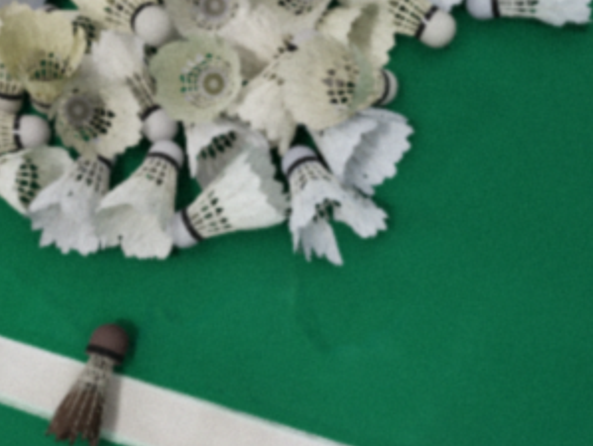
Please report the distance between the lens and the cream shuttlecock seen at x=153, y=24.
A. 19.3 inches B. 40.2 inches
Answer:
A
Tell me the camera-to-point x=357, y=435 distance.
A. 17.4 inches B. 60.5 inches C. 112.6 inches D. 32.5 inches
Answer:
A
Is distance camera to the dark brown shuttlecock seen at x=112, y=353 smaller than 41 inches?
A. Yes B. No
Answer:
A
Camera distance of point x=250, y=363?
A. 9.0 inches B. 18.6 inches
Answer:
B
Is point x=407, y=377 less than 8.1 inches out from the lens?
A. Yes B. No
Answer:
B
